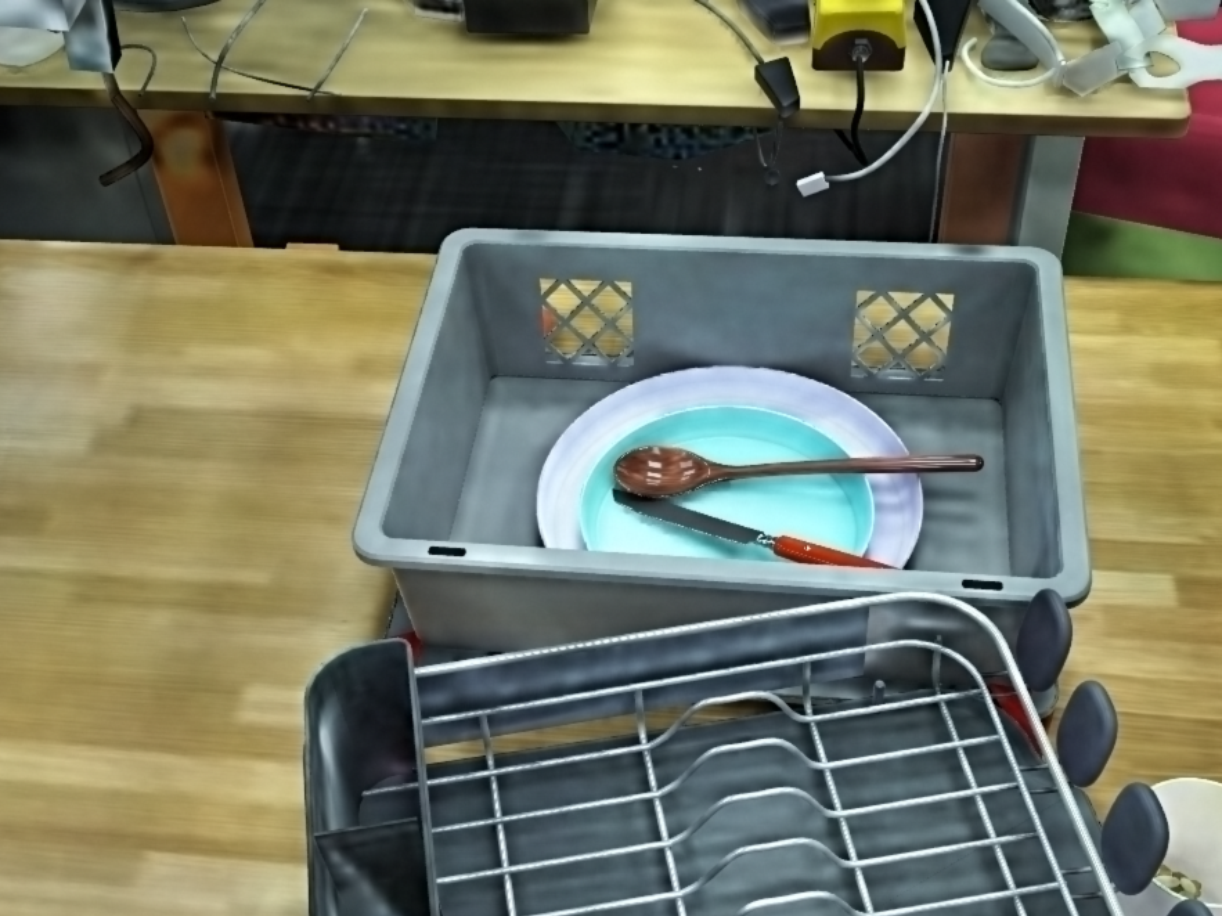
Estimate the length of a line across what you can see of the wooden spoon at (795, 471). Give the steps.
Real size ≈ 23.2 cm
Opposite edges: (613, 471), (978, 471)
Size in pixels = 978 - 613 = 365 px
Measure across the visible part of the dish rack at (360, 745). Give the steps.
Real size ≈ 5.6 cm
Opposite edges: (307, 852), (432, 850)
Size in pixels = sqrt((432 - 307)^2 + (852 - 850)^2) = 125 px
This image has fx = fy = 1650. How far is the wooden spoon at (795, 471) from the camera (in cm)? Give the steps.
Distance = focal length * real size / size in pixels = 1650 * 23.2 / 365 = 104.9 cm
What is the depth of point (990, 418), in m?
1.10
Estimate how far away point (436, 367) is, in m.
1.02
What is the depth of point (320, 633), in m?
1.02
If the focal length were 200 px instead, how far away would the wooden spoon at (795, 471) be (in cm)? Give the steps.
Distance = focal length * real size / size in pixels = 200 * 23.2 / 365 = 12.7 cm
